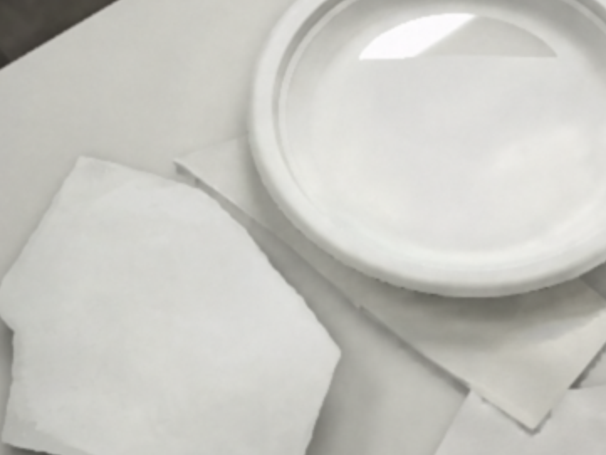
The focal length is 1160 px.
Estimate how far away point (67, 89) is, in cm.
64.1
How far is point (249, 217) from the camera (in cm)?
60.0
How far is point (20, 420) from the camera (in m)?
0.541
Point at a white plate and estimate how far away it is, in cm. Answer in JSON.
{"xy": [470, 160], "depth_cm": 60.9}
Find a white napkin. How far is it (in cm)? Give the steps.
Position in the image: (167, 392)
Edge pixels: (0, 286), (330, 380)
Span in pixels = sqrt((330 - 0)^2 + (380 - 286)^2) = 343 px
Actual span: about 17.2 cm
Depth = focal length * actual span / span in pixels = 1160 * 17.2 / 343 = 58.2 cm
